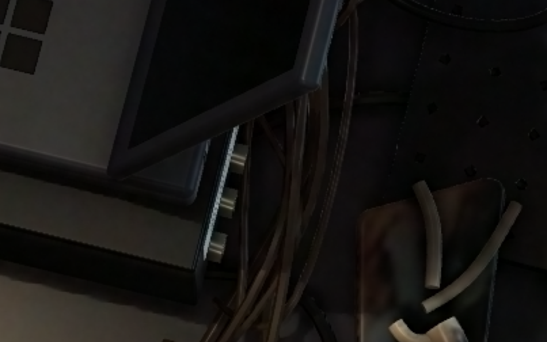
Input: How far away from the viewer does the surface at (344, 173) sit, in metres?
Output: 1.52 m
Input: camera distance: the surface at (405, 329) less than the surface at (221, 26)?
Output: Nope
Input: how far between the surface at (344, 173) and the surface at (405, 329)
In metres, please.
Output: 0.09 m
